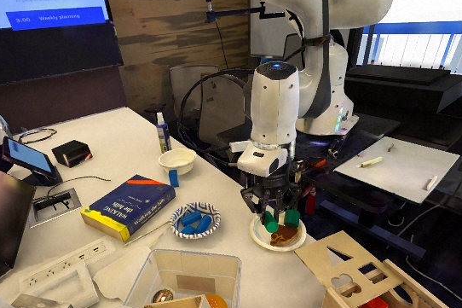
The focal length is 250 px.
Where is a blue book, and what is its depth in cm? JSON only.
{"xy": [143, 203], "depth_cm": 80.2}
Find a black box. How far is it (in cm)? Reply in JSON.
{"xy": [80, 149], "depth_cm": 116.0}
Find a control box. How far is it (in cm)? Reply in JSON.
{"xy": [416, 97], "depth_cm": 99.2}
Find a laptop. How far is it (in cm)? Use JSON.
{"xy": [6, 212], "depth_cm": 71.5}
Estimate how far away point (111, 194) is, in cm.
85.2
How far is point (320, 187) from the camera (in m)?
0.66
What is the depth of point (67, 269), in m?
0.63
